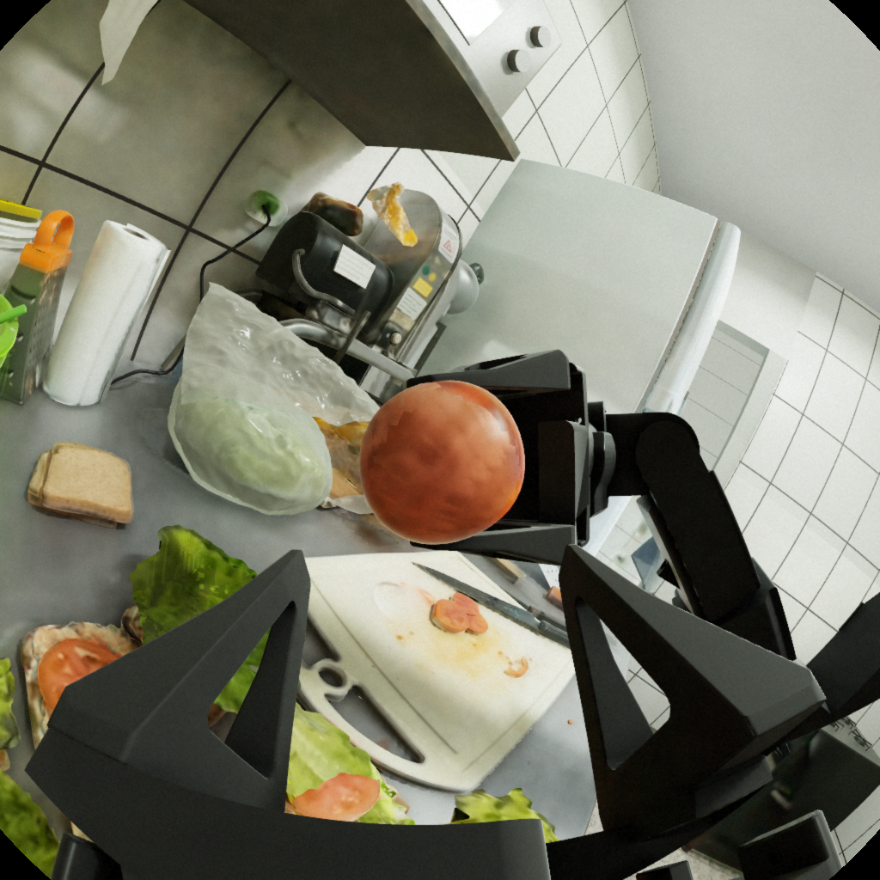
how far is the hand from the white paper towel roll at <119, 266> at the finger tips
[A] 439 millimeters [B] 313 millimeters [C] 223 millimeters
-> [A] 439 millimeters
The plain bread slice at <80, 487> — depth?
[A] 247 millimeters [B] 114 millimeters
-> [A] 247 millimeters
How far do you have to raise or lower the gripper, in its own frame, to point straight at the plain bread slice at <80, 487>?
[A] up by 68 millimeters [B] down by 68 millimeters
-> [B] down by 68 millimeters
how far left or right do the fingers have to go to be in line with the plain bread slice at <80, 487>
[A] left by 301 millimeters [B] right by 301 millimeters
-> [A] left by 301 millimeters
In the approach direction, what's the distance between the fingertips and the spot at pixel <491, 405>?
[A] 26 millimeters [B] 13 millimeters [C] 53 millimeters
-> [C] 53 millimeters
